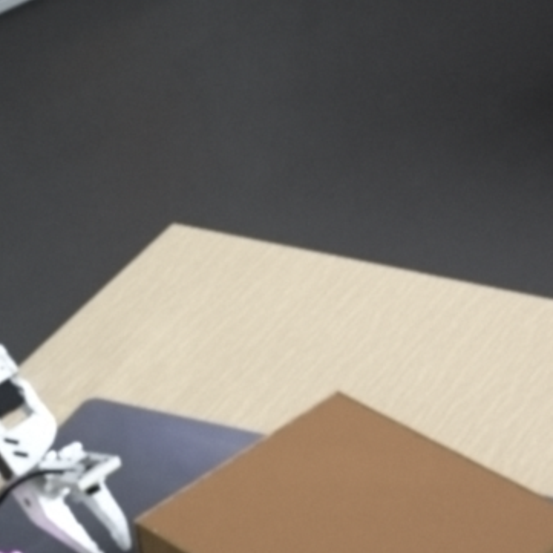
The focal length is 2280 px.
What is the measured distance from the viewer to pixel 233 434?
216.5 cm

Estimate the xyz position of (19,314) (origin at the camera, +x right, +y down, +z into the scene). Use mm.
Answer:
(-428, 64, 3802)

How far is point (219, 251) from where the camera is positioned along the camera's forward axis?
2.46 meters

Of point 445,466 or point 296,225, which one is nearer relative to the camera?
point 445,466

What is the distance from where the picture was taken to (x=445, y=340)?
2264 millimetres

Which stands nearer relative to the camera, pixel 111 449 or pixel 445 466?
pixel 445 466

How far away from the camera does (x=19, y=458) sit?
1.97m

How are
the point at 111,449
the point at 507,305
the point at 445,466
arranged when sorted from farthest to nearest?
the point at 507,305 > the point at 111,449 > the point at 445,466

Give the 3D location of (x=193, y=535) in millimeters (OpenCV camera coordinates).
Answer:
(-69, 216, 1898)

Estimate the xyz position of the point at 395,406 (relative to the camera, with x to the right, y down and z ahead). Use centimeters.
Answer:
(11.4, 12.4, 217.8)

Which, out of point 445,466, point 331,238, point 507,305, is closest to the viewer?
point 445,466

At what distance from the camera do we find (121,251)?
3938mm

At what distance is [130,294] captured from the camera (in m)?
2.40

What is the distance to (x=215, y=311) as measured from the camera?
92.84 inches

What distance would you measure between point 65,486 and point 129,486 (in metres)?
0.20

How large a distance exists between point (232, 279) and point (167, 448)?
0.989 feet

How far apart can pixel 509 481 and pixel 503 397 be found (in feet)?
0.89

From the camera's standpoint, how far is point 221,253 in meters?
2.46

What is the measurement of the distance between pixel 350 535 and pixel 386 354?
1.342ft

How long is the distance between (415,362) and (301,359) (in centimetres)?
11.6

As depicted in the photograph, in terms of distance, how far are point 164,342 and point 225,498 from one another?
41.0 cm

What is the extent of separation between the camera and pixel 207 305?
93.30 inches

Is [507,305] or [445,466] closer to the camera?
[445,466]
